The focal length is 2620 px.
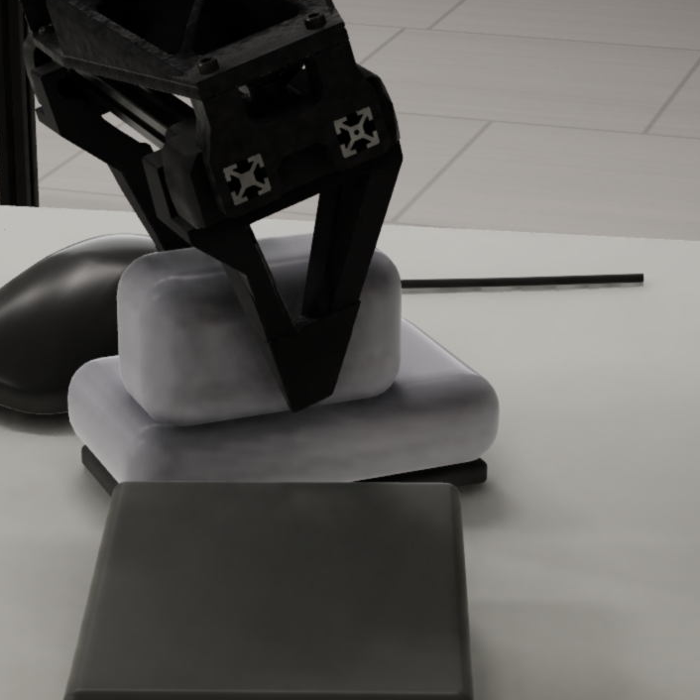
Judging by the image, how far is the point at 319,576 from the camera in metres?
0.62

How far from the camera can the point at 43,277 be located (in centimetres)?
83.3

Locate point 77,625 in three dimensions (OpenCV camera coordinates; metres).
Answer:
(-0.070, 0.071, 0.677)

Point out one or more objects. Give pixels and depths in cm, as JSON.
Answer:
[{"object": "cable", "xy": [468, 283], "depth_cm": 92.0}]

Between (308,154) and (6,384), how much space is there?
0.641 feet

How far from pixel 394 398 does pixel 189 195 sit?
0.410 ft

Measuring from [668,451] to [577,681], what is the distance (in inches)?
5.96

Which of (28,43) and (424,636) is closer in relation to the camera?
(424,636)

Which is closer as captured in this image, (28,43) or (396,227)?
(28,43)

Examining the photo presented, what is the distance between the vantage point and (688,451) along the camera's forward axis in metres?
0.79

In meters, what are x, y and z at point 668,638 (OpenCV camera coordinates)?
(0.082, 0.074, 0.670)

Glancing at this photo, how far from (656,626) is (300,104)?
0.539ft

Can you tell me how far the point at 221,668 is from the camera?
0.58m

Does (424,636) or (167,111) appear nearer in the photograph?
(424,636)

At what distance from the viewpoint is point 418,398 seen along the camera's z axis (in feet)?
2.43

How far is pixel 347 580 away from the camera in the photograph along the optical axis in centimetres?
62.1

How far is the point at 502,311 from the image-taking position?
900mm

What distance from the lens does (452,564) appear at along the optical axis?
24.79 inches
